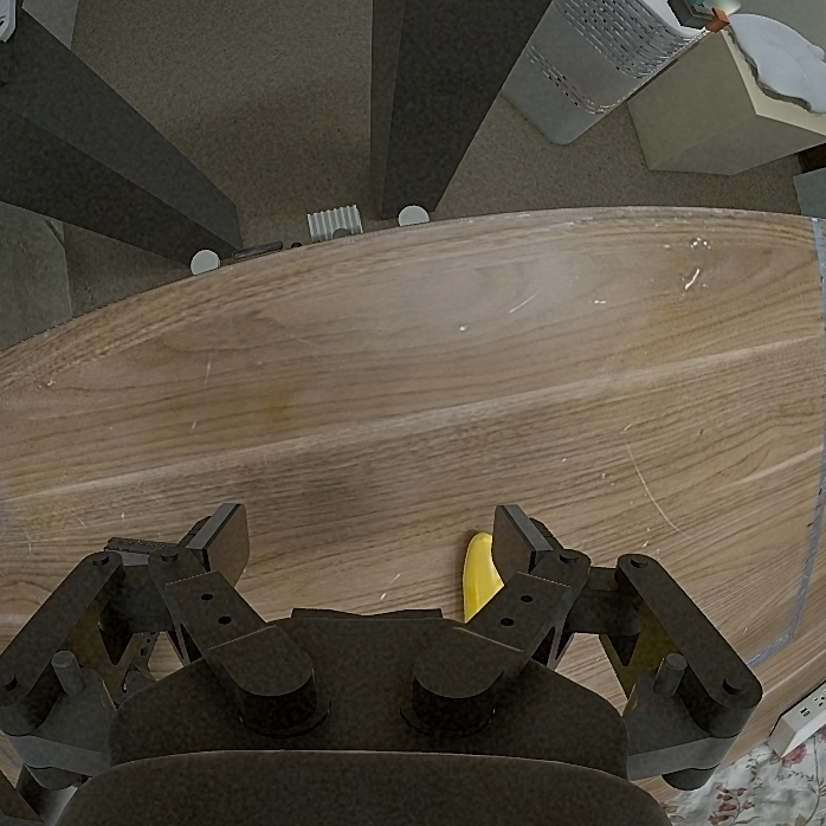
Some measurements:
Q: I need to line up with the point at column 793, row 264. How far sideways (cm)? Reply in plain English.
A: From here, 35.3 centimeters to the right.
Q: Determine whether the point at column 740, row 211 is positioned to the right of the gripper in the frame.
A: yep
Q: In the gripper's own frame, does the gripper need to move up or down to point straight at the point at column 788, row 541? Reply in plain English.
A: It's down in the gripper's frame.
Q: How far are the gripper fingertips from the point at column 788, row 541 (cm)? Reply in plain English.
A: Distance is 43.0 centimeters.
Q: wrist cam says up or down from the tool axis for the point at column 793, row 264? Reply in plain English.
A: Go up.
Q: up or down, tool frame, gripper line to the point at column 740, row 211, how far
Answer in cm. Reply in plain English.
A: Moving 17.9 centimeters up aligns it.
